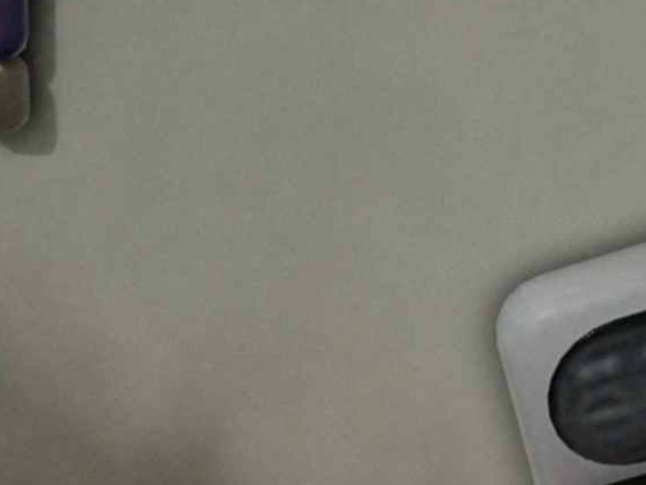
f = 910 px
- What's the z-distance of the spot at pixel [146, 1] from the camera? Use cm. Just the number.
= 18.5
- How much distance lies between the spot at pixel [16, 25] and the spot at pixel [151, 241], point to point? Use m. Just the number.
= 0.052
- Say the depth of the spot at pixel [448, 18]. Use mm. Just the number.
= 188
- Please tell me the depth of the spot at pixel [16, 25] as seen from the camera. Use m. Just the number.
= 0.176
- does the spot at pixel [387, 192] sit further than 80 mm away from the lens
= Yes.
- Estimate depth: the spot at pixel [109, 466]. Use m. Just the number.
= 0.220
